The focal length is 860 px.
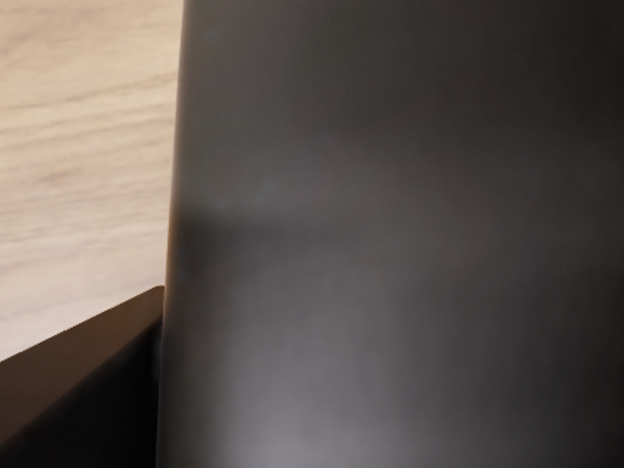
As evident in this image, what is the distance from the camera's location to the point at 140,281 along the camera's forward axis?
25.7 cm

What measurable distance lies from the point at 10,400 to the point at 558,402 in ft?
0.158

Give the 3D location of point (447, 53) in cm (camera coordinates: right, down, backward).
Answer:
(1.3, -1.8, -8.4)

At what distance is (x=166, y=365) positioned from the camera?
0.087m

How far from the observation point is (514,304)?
80 millimetres

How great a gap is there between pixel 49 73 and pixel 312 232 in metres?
0.206

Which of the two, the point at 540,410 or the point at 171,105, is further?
the point at 171,105

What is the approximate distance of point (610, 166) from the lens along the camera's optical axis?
0.269 ft

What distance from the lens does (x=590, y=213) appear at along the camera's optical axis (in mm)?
81

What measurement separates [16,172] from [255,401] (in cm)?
20.4

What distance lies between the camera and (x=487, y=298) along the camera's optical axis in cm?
8.0

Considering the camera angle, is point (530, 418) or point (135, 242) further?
point (135, 242)

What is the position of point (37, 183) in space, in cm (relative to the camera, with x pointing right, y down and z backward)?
(-8.2, -1.5, -26.2)

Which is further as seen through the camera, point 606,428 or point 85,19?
point 85,19

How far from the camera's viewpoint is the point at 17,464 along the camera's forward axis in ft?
0.214

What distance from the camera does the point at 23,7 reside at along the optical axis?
0.268 m

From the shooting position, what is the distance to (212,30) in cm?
8.9

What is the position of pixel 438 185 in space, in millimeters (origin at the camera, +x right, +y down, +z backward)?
(12, -5, -82)
